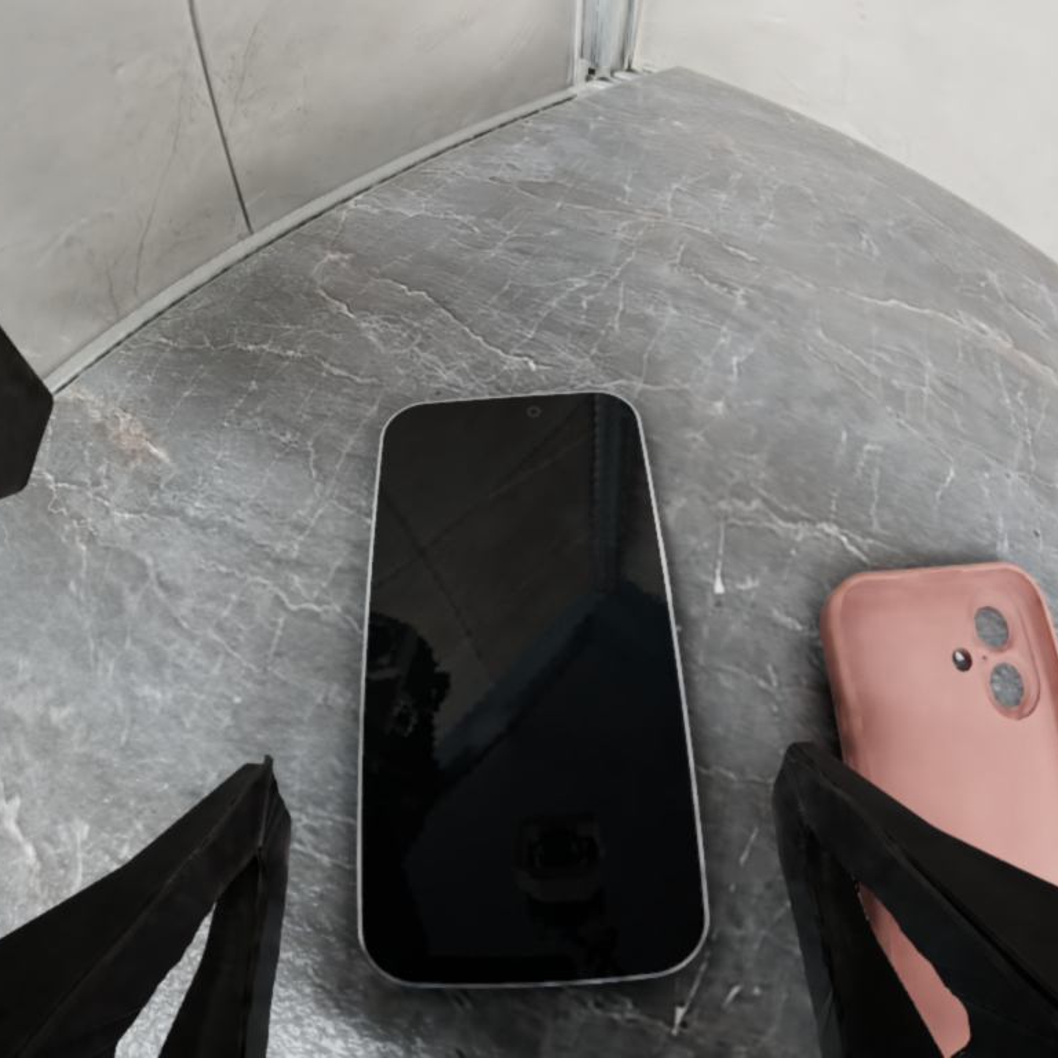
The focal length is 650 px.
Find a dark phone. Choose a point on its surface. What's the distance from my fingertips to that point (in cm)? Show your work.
Where the fingertips would meet: pixel (531, 797), depth ≈ 9.8 cm
Dark phone: pixel (568, 761), depth ≈ 13.0 cm
Ahead = object depth - fingertip depth = 13.0 - 9.8 = 3.2 cm
Right of the fingertips ≈ 0.8 cm
Down from the fingertips ≈ 0.5 cm
Total distance = √(ahead² + right² + down²) = √(3.2² + 0.8² + 0.5²) = 3.3 cm
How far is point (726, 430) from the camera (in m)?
0.19
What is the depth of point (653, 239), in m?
0.23
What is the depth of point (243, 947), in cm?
7.8
